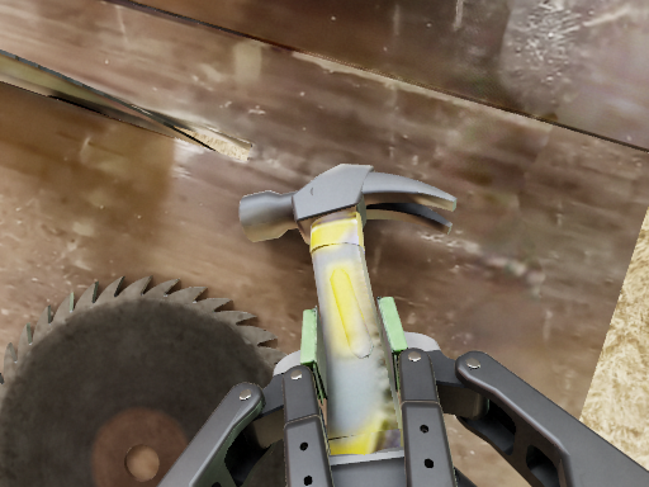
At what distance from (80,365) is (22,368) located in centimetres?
4.8

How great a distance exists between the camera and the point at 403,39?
0.229m

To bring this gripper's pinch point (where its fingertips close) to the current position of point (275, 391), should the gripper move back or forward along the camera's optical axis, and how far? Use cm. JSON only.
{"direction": "back", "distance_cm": 4.3}

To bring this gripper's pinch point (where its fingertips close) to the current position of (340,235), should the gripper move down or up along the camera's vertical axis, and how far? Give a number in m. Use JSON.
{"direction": "up", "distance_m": 0.044}

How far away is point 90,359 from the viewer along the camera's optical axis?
23.8 cm

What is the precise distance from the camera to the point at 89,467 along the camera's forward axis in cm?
23.6

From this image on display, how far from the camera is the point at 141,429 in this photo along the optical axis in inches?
9.22

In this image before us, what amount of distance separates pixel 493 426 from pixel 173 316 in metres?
0.213

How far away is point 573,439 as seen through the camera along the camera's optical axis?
8.1 centimetres

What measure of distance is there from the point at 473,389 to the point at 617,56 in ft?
0.867

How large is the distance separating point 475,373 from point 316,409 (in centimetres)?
5.4

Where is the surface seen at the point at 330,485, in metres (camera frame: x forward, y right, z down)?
(0.079, 0.001, 0.061)

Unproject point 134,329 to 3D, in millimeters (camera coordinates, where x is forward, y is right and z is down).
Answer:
(236, -143, 65)

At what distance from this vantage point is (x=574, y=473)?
0.074 metres

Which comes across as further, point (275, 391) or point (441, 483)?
point (275, 391)

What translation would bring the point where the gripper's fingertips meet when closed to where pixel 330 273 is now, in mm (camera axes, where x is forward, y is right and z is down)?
(4, -10, -23)

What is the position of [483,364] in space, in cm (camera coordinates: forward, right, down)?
(10.6, 5.4, 4.1)

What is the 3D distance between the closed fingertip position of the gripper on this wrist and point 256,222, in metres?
0.086

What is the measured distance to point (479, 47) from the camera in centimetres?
22.5

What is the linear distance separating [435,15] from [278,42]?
117 mm

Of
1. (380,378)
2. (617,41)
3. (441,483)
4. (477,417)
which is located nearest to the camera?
(441,483)

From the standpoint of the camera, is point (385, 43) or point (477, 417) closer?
point (477, 417)

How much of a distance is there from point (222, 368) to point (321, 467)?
169mm

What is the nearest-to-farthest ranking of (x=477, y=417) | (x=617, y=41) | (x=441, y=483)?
(x=441, y=483) → (x=477, y=417) → (x=617, y=41)

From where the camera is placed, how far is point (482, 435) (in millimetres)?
108

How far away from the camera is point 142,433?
23.4 centimetres

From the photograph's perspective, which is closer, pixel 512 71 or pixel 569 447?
pixel 569 447
